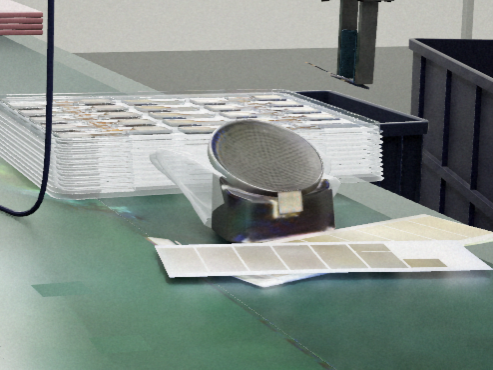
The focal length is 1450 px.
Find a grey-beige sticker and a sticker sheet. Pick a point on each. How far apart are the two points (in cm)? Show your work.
Grey-beige sticker: pixel (431, 263), depth ≈ 127.2 cm
Sticker sheet: pixel (269, 258), depth ≈ 127.2 cm
Gap in the image plane ≈ 14.2 cm
Depth gap = 127.2 − 127.2 = 0.0 cm
Distance = √(gap in the image plane² + depth gap²) = √(14.2² + 0.0²) = 14.2 cm
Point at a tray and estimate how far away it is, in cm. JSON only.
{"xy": [174, 115], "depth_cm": 167.6}
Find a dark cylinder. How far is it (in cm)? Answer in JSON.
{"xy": [252, 163], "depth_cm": 137.9}
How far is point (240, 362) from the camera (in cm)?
101.8
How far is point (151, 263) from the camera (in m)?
1.267
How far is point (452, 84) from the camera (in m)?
3.076
